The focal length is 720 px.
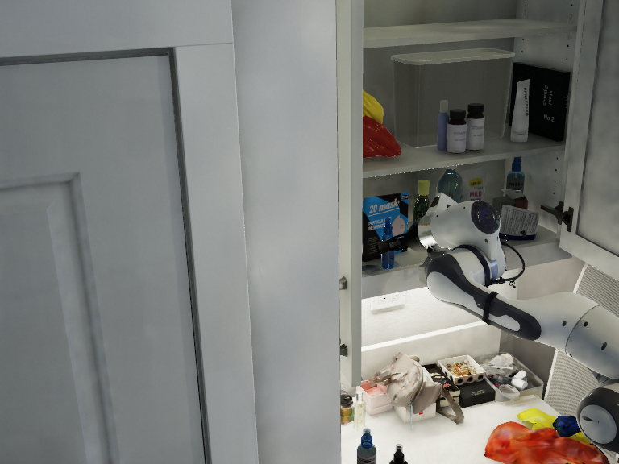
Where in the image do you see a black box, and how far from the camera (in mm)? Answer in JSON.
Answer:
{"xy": [469, 394], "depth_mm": 2121}

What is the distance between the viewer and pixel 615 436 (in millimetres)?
1213

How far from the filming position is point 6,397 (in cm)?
105.3

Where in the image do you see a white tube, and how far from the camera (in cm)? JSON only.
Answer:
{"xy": [518, 132], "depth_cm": 184.4}

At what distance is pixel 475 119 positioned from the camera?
5.746ft

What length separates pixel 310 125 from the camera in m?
1.073

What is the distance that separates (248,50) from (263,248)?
0.984ft

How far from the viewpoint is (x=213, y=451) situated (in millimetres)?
1191

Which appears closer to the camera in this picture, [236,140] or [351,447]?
[236,140]

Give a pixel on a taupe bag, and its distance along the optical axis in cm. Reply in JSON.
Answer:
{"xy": [402, 381], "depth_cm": 201.1}

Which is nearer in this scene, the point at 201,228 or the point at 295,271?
the point at 201,228

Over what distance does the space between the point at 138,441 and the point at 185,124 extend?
1.700 feet

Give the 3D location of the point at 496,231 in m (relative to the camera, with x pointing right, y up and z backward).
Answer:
(0.373, 0.001, -1.440)

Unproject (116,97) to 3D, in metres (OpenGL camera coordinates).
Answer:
(-0.257, 0.179, -0.960)

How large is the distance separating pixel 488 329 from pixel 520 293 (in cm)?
15.3

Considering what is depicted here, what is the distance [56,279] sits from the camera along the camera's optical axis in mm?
1020

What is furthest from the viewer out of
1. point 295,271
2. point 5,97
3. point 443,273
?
point 443,273

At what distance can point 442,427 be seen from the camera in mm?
2031

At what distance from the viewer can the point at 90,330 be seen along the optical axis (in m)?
1.071

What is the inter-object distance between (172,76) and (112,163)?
143 millimetres
